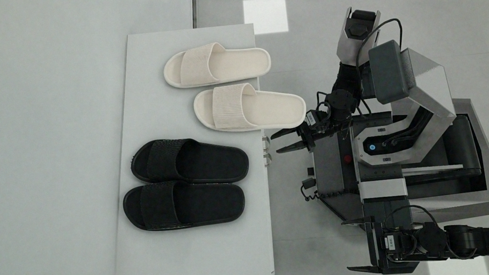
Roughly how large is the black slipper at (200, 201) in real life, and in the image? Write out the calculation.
Actual size ~ 25.3 cm
Opposite edges: (124, 212), (244, 195)
Size in pixels = sqrt((244 - 124)**2 + (212 - 195)**2) = 121 px
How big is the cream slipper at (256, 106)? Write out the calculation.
Actual size ~ 24.9 cm
Opposite edges: (194, 110), (305, 103)
Size in pixels = sqrt((305 - 194)**2 + (110 - 103)**2) = 111 px
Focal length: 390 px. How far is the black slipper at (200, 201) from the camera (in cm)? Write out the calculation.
Distance = focal length * actual size / size in pixels = 390 * 25.3 / 121 = 81.5 cm
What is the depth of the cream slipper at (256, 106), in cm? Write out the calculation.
Distance = focal length * actual size / size in pixels = 390 * 24.9 / 111 = 87.5 cm
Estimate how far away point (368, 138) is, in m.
1.326
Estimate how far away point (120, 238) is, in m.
0.816
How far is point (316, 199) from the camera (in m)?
1.624
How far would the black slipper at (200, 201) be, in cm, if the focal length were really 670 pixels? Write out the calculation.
Distance = focal length * actual size / size in pixels = 670 * 25.3 / 121 = 140.1 cm
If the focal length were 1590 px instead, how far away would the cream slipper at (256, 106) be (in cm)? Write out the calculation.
Distance = focal length * actual size / size in pixels = 1590 * 24.9 / 111 = 356.7 cm
